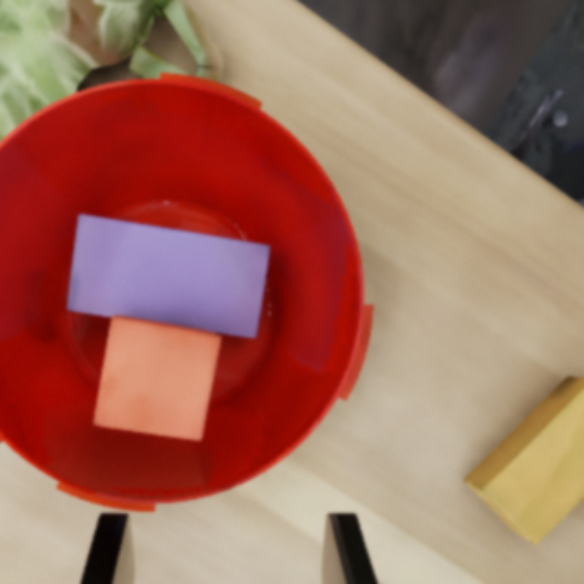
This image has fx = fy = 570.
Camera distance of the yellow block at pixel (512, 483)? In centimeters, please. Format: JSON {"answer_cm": 26.1}
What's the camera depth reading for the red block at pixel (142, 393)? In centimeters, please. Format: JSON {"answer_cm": 17.7}
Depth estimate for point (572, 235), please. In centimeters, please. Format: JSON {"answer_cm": 29.6}
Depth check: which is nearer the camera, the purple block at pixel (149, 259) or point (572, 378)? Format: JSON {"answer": "purple block at pixel (149, 259)"}
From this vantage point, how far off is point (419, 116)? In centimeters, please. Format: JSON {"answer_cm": 28.8}
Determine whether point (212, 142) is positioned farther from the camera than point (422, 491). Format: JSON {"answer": false}
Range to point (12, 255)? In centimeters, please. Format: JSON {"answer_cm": 21.5}
